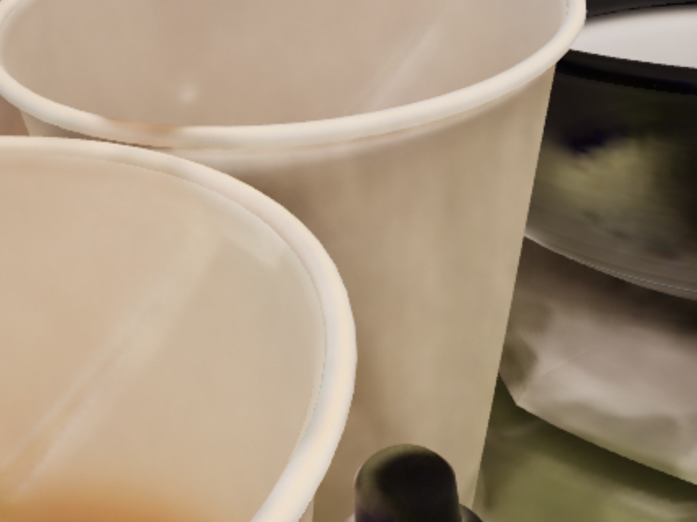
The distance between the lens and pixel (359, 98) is 181 millimetres.
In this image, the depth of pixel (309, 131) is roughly 105 millimetres.
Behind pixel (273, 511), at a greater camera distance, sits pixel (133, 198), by 43 millimetres.
